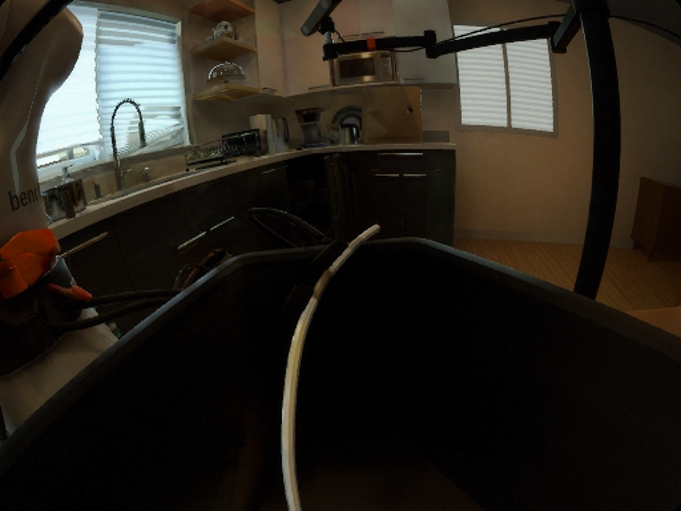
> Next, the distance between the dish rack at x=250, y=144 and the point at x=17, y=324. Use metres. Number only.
1.847
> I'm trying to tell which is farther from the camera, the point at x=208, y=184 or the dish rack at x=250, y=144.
dish rack at x=250, y=144
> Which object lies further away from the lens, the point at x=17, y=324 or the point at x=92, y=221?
point at x=92, y=221
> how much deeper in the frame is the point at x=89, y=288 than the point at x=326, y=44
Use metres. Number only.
0.094
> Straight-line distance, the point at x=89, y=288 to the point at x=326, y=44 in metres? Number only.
0.896
